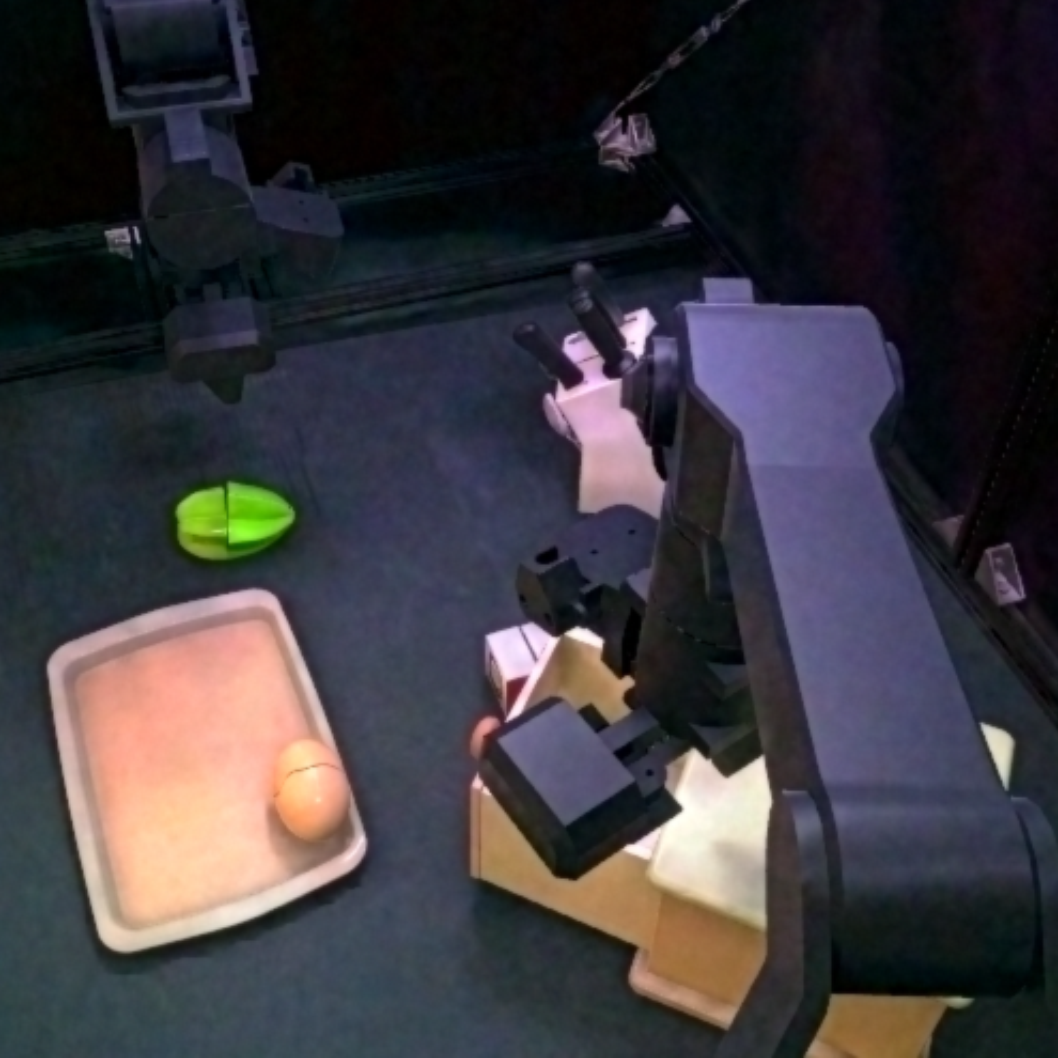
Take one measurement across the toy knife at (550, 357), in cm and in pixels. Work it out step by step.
True size ≈ 6.0 cm
Edge pixels: (517, 325), (579, 386)
Apparent size = √((579 - 517)² + (386 - 325)²) = 87 px
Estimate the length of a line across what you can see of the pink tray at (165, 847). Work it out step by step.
True size ≈ 15.3 cm
Edge pixels: (68, 807), (329, 726)
Apparent size = √((329 - 68)² + (807 - 726)²) = 273 px
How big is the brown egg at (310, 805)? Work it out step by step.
True size ≈ 4.1 cm
Edge pixels: (288, 828), (344, 773)
Apparent size = √((344 - 288)² + (828 - 773)²) = 78 px
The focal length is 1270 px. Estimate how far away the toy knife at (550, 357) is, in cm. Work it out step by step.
Depth = focal length × true size / apparent size = 1270 × 6.0 / 87 = 87.6 cm
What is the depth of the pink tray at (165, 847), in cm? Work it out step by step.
Depth = focal length × true size / apparent size = 1270 × 15.3 / 273 = 71.2 cm
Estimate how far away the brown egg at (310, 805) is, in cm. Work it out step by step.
Depth = focal length × true size / apparent size = 1270 × 4.1 / 78 = 66.8 cm
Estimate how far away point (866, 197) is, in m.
0.906
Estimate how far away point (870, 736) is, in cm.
26.0
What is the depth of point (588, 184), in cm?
124.0
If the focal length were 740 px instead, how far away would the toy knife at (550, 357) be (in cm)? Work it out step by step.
Depth = focal length × true size / apparent size = 740 × 6.0 / 87 = 51.0 cm
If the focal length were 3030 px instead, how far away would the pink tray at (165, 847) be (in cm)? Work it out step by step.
Depth = focal length × true size / apparent size = 3030 × 15.3 / 273 = 169.8 cm
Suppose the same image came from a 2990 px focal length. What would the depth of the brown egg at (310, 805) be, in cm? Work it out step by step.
Depth = focal length × true size / apparent size = 2990 × 4.1 / 78 = 157.2 cm
